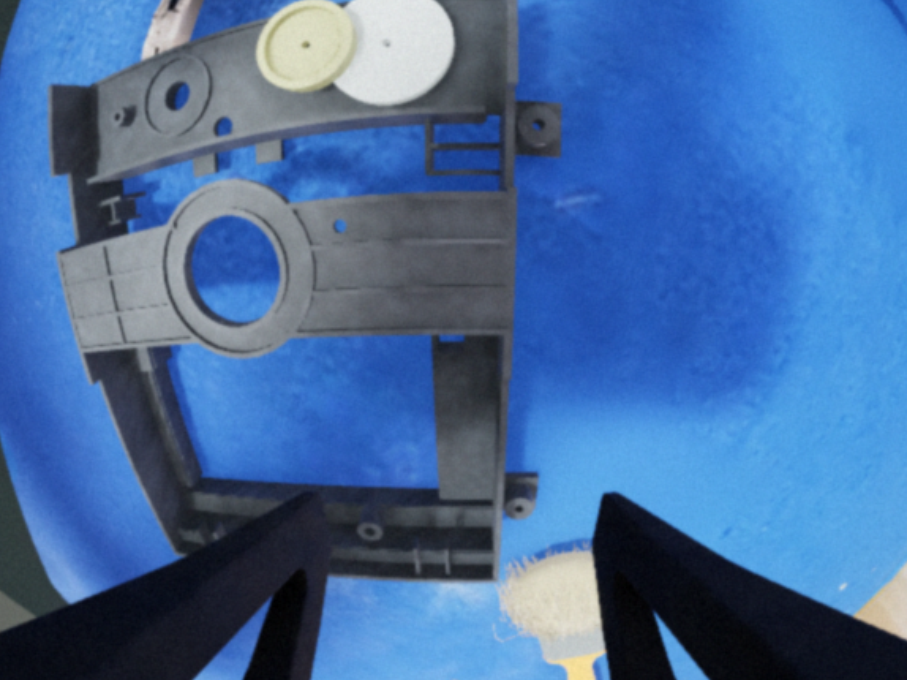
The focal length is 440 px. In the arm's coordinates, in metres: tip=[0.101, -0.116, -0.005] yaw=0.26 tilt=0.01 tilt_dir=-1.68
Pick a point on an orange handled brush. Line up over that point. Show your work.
Orange handled brush: pixel (572, 598)
Where the gripper would land: (465, 397)
Error right in the picture ≈ 0.041 m
Error up in the picture ≈ -0.083 m
Picture right, in the arm's axes = (cos(yaw), sin(yaw)) = (cos(0.26), sin(0.26)) = (0.966, 0.257)
Picture up, in the arm's axes = (-sin(yaw), cos(yaw)) = (-0.257, 0.966)
Move = error right × picture right + error up × picture up = 0.041 × (0.966, 0.257) + (-0.083) × (-0.257, 0.966) = (0.061, -0.070) m
Goal = tip + move = (0.101, -0.116) + (0.061, -0.070) = (0.162, -0.186) m
Distance to move = √(0.061² + (-0.070)²) = 0.093 m
Lined up before moving (within 0.02 m)? 0.093 ≥ 0.02, so no
